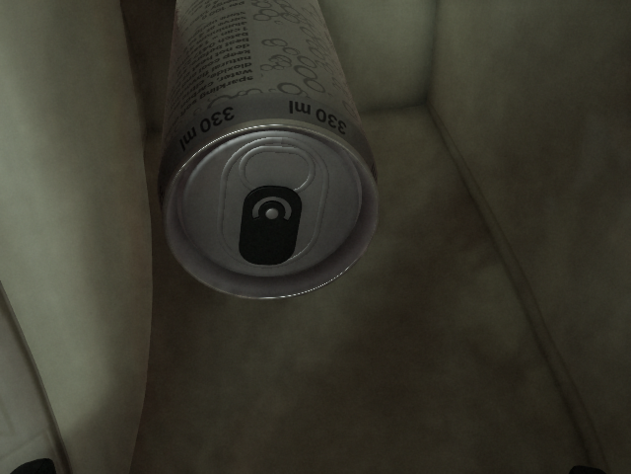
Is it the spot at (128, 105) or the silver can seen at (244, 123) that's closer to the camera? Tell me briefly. Pretty sure it's the spot at (128, 105).
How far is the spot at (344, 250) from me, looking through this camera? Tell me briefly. Around 18.3 cm.
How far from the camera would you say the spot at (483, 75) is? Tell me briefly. 26.7 cm.
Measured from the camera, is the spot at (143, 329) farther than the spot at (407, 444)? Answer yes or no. No.
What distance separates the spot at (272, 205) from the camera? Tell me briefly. 16.9 cm.
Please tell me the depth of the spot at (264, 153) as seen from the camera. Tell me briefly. The spot at (264, 153) sits about 16.1 cm away.
